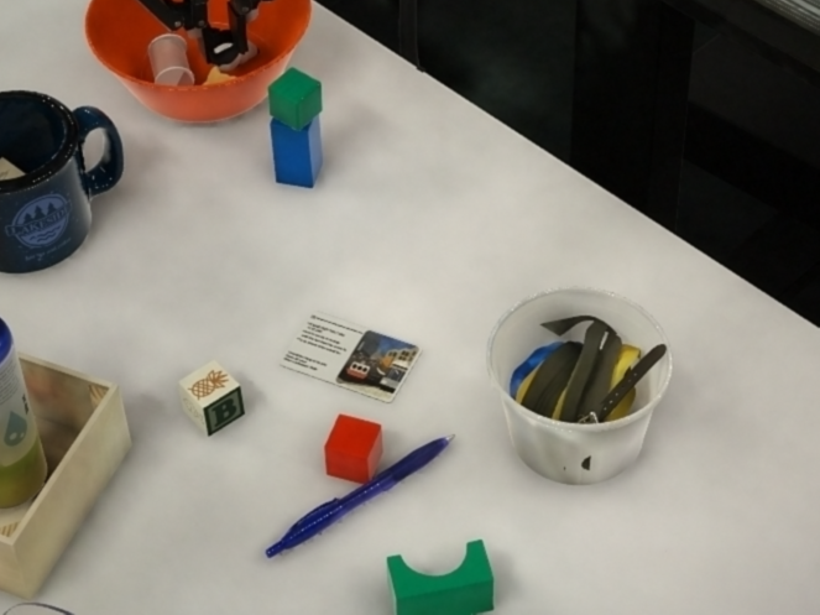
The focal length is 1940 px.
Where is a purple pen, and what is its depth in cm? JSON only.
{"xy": [390, 475], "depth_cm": 124.3}
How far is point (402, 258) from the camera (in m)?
1.39
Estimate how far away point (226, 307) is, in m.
1.37
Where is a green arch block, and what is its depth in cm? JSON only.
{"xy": [413, 589], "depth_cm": 115.6}
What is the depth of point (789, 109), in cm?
212.8
